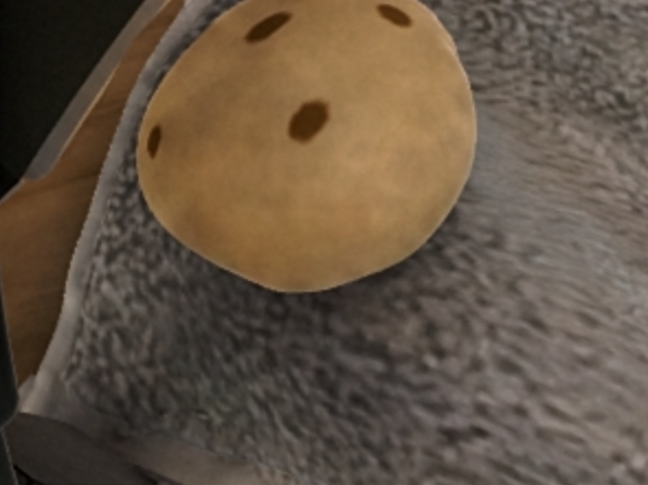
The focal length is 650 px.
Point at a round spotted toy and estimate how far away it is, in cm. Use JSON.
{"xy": [269, 121], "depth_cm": 7.3}
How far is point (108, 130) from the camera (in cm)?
13.9
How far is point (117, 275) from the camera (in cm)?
10.6
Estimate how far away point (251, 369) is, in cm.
9.6
